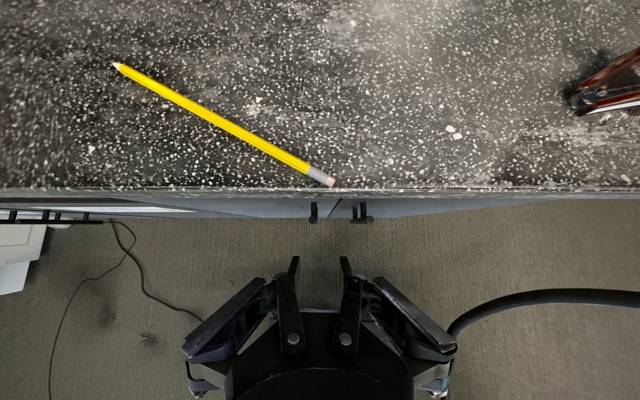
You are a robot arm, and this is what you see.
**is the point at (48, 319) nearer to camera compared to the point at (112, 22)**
No.

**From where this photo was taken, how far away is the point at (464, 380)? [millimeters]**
882 millimeters.

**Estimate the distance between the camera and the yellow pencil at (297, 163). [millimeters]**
124 millimeters.

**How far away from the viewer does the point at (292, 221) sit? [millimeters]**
983 millimeters.

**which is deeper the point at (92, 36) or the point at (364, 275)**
The point at (364, 275).

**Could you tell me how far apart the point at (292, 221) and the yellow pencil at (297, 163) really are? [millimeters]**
880 millimeters.

